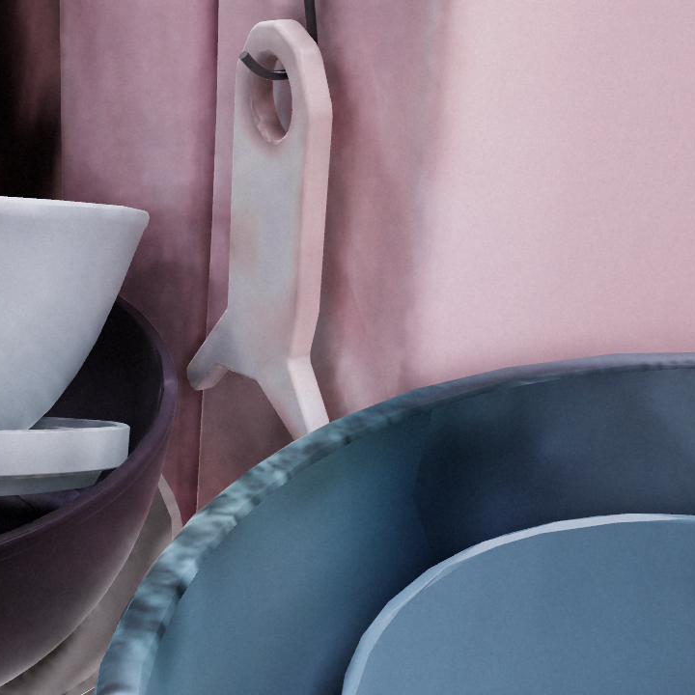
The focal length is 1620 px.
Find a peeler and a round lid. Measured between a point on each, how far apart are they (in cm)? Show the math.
Peeler: at (283, 214), depth ≈ 34.6 cm
Round lid: at (69, 443), depth ≈ 34.0 cm
Offset in the image plane ≈ 6.6 cm
Depth offset = 34.6 - 34.0 = 0.6 cm
Distance = √(offset in the image plane² + depth offset²) = √(6.6² + 0.6²) = 6.6 cm
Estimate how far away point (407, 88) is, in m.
0.31
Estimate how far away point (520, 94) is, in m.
0.31
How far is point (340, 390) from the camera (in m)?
0.36
